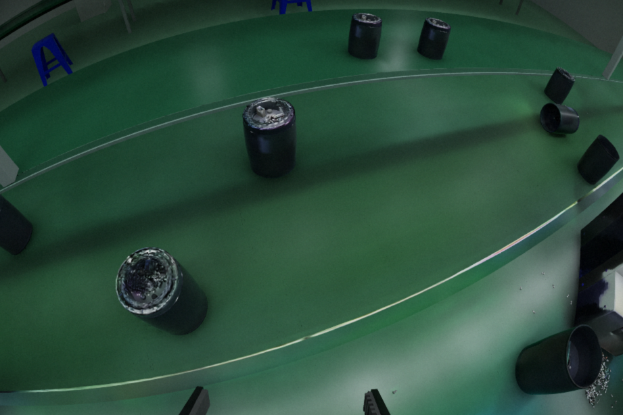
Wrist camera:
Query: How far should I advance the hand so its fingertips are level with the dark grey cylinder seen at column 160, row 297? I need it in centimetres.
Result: Something like 9.1 centimetres.
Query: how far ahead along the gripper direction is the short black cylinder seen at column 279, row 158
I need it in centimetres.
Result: About 24.7 centimetres along the axis.
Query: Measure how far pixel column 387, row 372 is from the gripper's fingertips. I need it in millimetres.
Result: 177 millimetres away.
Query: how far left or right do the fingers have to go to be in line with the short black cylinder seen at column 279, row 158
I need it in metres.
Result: Something like 0.018 metres to the left.
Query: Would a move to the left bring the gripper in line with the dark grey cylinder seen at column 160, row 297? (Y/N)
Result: Y
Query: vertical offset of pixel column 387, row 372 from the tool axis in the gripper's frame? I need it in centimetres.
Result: The gripper's vertical error to pixel column 387, row 372, expressed in its own frame, is 6.7 centimetres down.
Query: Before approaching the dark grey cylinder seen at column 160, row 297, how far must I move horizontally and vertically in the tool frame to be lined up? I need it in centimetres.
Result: You'd move 11.0 centimetres to the left and 2.8 centimetres up.
